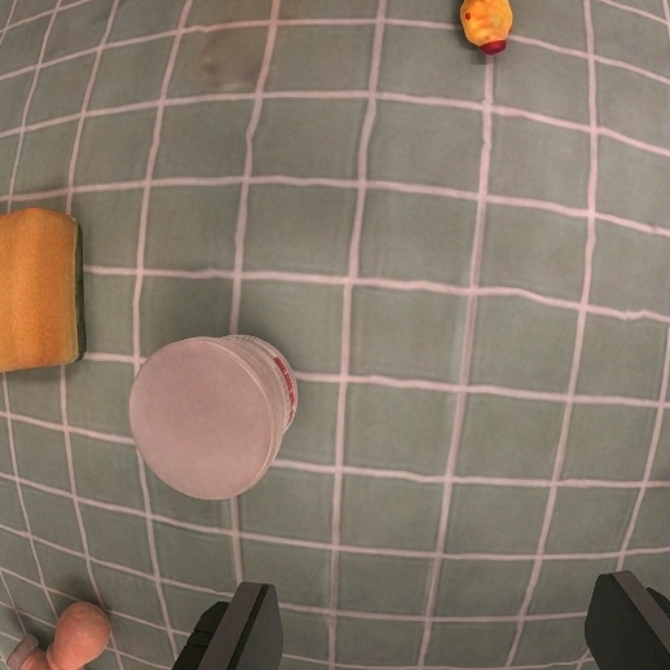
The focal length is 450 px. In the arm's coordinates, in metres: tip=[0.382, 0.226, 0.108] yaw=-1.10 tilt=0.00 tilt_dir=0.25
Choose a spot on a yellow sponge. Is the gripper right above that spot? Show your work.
Yellow sponge: pixel (5, 296)
Where the gripper would land: (418, 463)
Offset right in the picture: about -0.171 m
Offset up in the picture: about 0.077 m
Picture right, in the arm's axes = (cos(yaw), sin(yaw)) = (cos(-1.10), sin(-1.10)) = (0.454, -0.891)
Picture up, in the arm's axes = (-sin(yaw), cos(yaw)) = (0.891, 0.454)
Move = offset right * picture right + offset up * picture up = -0.171 * (0.454, -0.891) + 0.077 * (0.891, 0.454) = (-0.009, 0.187) m
New position = tip + move = (0.382, 0.226) + (-0.009, 0.187) = (0.373, 0.413) m
Length of the move = sqrt((-0.009)^2 + 0.187^2) = 0.187 m
Lined up (within 0.02 m)? 0.187 >= 0.02, so no
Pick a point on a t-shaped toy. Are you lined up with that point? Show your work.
T-shaped toy: pixel (70, 644)
Where the gripper would land: (418, 463)
Offset right in the picture: about -0.191 m
Offset up in the picture: about -0.111 m
Picture right, in the arm's axes = (cos(yaw), sin(yaw)) = (cos(-1.10), sin(-1.10)) = (0.454, -0.891)
Picture up, in the arm's axes = (-sin(yaw), cos(yaw)) = (0.891, 0.454)
Move = offset right * picture right + offset up * picture up = -0.191 * (0.454, -0.891) + (-0.111) * (0.891, 0.454) = (-0.186, 0.120) m
New position = tip + move = (0.382, 0.226) + (-0.186, 0.120) = (0.196, 0.346) m
Length of the move = sqrt((-0.186)^2 + 0.120^2) = 0.221 m
Lined up (within 0.02 m)? 0.221 >= 0.02, so no
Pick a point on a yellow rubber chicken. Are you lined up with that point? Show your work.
Yellow rubber chicken: pixel (479, 26)
Where the gripper would land: (418, 463)
Offset right in the picture: about 0.023 m
Offset up in the picture: about 0.182 m
Picture right, in the arm's axes = (cos(yaw), sin(yaw)) = (cos(-1.10), sin(-1.10)) = (0.454, -0.891)
Picture up, in the arm's axes = (-sin(yaw), cos(yaw)) = (0.891, 0.454)
Move = offset right * picture right + offset up * picture up = 0.023 * (0.454, -0.891) + 0.182 * (0.891, 0.454) = (0.173, 0.062) m
New position = tip + move = (0.382, 0.226) + (0.173, 0.062) = (0.555, 0.288) m
Length of the move = sqrt(0.173^2 + 0.062^2) = 0.184 m
Lined up (within 0.02 m)? 0.184 >= 0.02, so no
